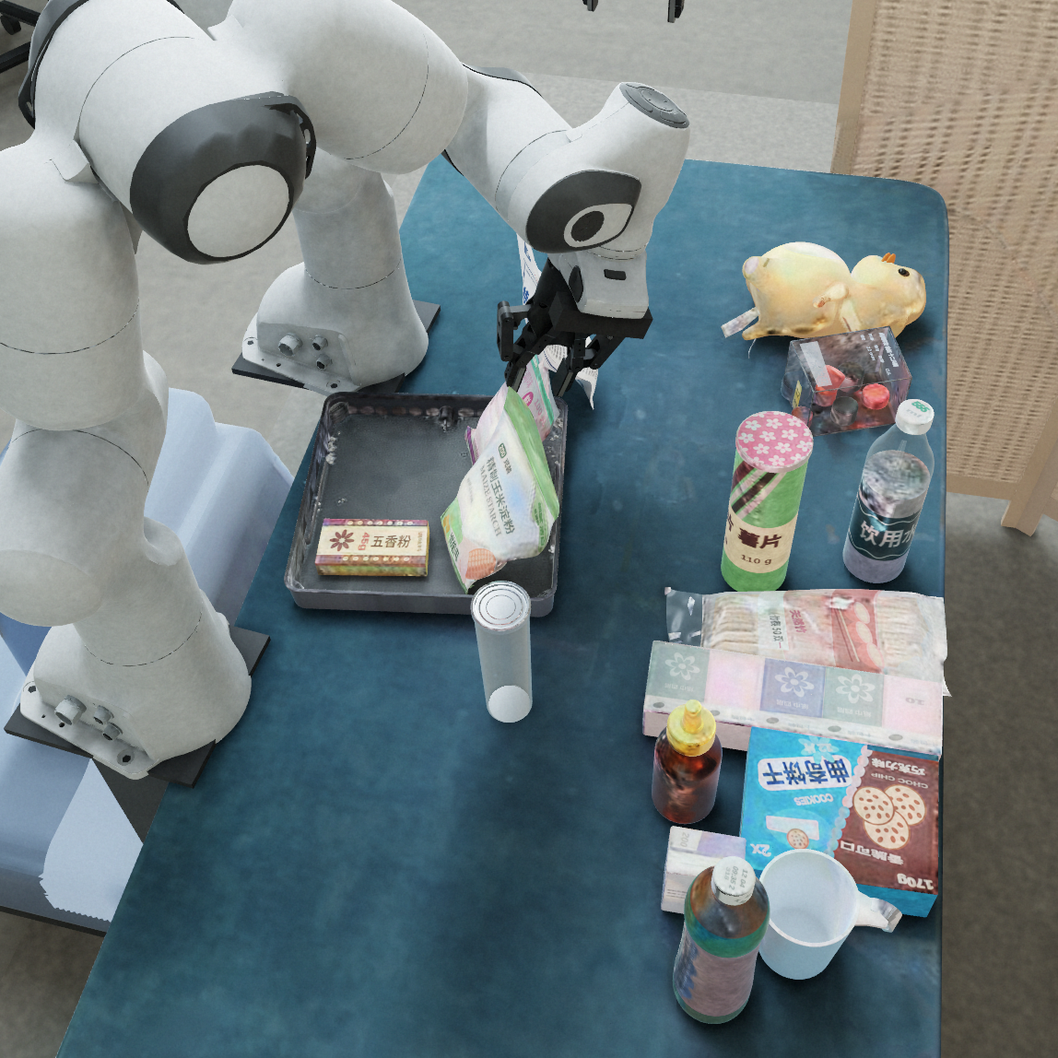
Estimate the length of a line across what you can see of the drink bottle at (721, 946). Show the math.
Real size ≈ 5.7 cm
Opposite edges: (682, 936), (756, 956)
Size in pixels = √((756 − 682)² + (956 − 936)²) = 77 px
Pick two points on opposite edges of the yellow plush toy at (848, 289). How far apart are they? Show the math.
Real size ≈ 19.6 cm
Opposite edges: (753, 302), (923, 279)
Size in pixels = √((923 − 753)² + (302 − 279)²) = 172 px
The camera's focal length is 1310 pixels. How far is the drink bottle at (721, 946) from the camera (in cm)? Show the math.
Depth = focal length × real size / size in pixels = 1310 × 5.7 / 77 = 97.0 cm
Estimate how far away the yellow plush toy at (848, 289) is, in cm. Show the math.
Depth = focal length × real size / size in pixels = 1310 × 19.6 / 172 = 149.3 cm
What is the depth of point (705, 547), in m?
1.368
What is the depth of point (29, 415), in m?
0.892
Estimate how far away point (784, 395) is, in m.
1.492
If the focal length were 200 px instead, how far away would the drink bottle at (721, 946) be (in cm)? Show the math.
Depth = focal length × real size / size in pixels = 200 × 5.7 / 77 = 14.8 cm
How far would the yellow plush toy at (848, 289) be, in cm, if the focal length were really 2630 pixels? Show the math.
Depth = focal length × real size / size in pixels = 2630 × 19.6 / 172 = 299.7 cm
